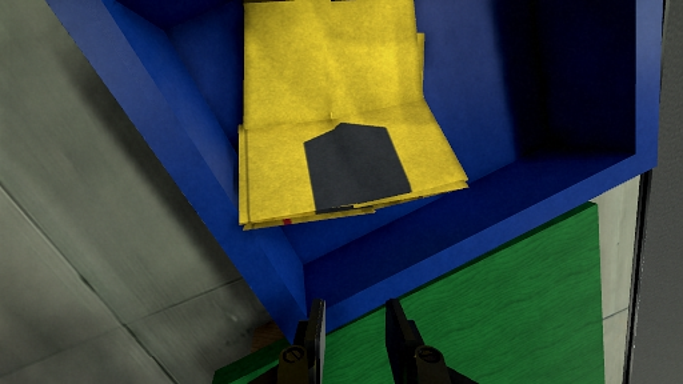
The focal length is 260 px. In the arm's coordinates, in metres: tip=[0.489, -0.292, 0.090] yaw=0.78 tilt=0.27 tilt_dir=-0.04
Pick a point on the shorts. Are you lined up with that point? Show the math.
Shorts: pixel (312, 71)
Spot straight below the gripper: (329, 236)
Gap right in the picture ≈ -0.014 m
Gap up in the picture ≈ 0.153 m
Picture right, in the arm's axes = (cos(yaw), sin(yaw)) = (cos(0.78), sin(0.78)) = (0.711, 0.703)
Picture up, in the arm's axes = (-sin(yaw), cos(yaw)) = (-0.703, 0.711)
Move = gap right · picture right + gap up · picture up = -0.014 · (0.711, 0.703) + 0.153 · (-0.703, 0.711) = (-0.118, 0.099) m
New position = tip + move = (0.489, -0.292) + (-0.118, 0.099) = (0.371, -0.193) m
Length of the move = √((-0.118)² + 0.099²) = 0.154 m
Lined up (within 0.02 m)? 0.154 ≥ 0.02, so no
